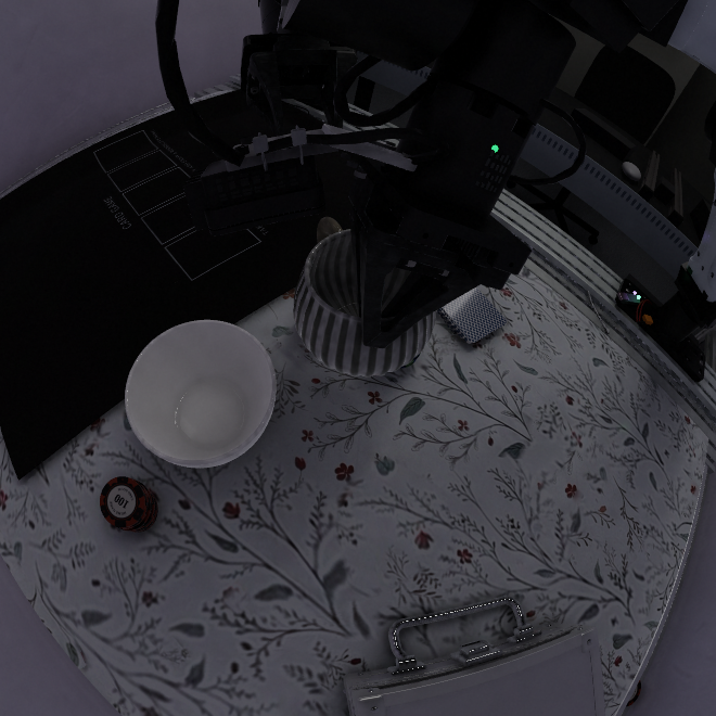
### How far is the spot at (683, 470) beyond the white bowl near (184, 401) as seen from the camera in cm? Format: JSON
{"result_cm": 5.1}

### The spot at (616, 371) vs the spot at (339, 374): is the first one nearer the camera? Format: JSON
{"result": false}

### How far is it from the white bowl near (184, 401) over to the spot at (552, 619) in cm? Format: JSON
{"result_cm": 39.5}

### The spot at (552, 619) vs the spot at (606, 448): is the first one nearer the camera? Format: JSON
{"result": true}

